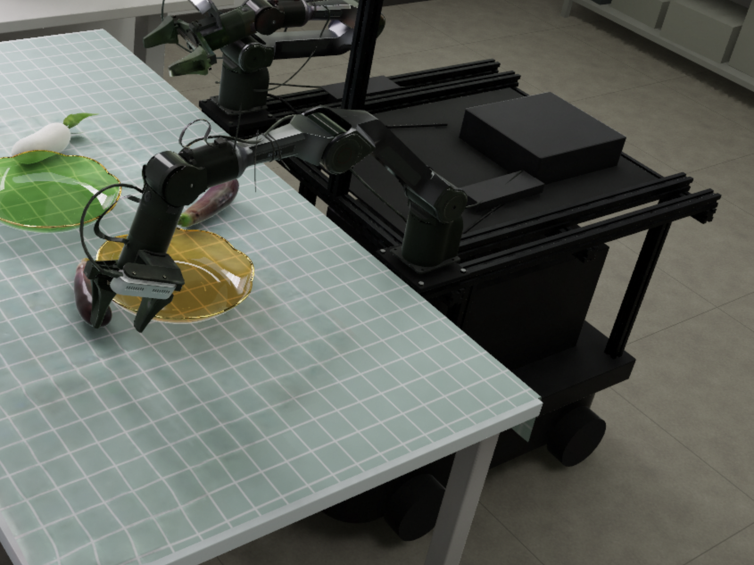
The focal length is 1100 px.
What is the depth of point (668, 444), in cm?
271.9
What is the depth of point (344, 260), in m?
1.837
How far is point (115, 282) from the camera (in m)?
1.403
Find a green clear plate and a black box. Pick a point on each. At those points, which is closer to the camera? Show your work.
Green clear plate: pixel (47, 204), depth ≈ 185.0 cm
Black box: pixel (545, 133), depth ≈ 228.4 cm
Compare the depths: 185.0 < 228.4
Answer: green clear plate
